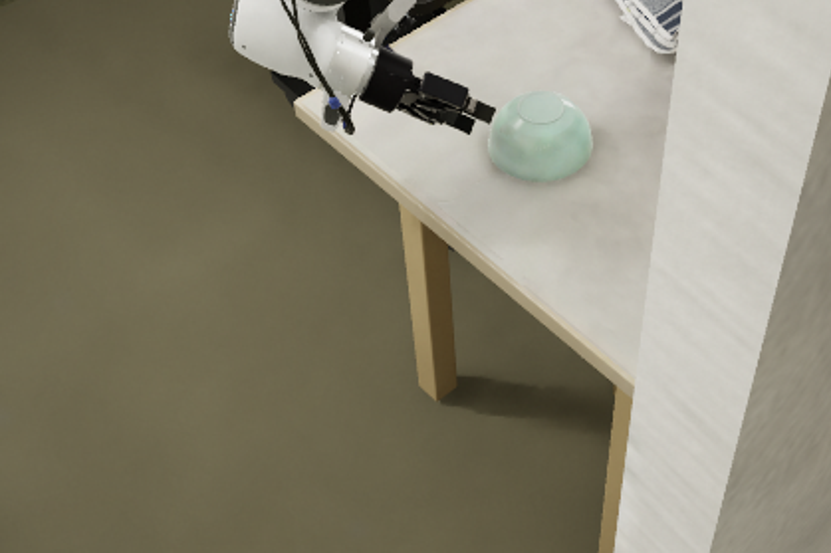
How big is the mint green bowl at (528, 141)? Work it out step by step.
Actual size ≈ 14.1 cm
Edge pixels: (490, 136), (590, 136)
Size in the image = 590 - 490 = 100 px
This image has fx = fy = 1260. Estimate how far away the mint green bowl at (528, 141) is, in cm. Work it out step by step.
Depth = focal length * actual size / size in the image = 1260 * 14.1 / 100 = 177.7 cm
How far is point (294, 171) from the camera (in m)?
2.83
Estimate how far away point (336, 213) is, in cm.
275.0
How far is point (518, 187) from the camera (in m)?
1.76
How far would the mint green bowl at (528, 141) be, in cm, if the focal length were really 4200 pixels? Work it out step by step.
Depth = focal length * actual size / size in the image = 4200 * 14.1 / 100 = 592.2 cm
